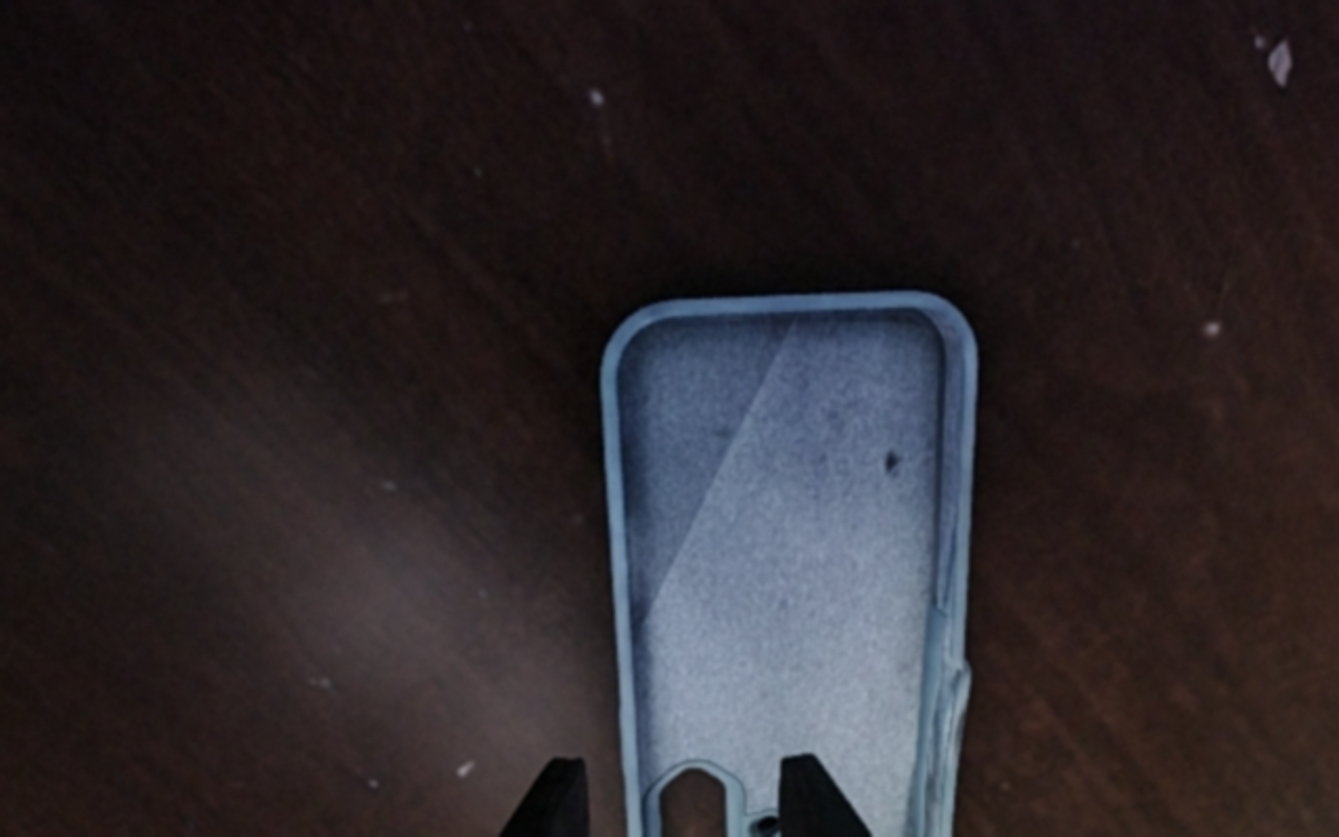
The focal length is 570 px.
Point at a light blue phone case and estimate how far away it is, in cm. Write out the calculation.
Pixel: (754, 511)
Opposite edges: (610, 563), (968, 563)
Apparent size = 968 - 610 = 358 px
Actual size ≈ 7.6 cm
Depth = focal length × actual size / apparent size = 570 × 7.6 / 358 = 12.1 cm
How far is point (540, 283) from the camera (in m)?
0.117
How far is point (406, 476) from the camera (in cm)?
12.2
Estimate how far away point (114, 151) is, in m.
0.108
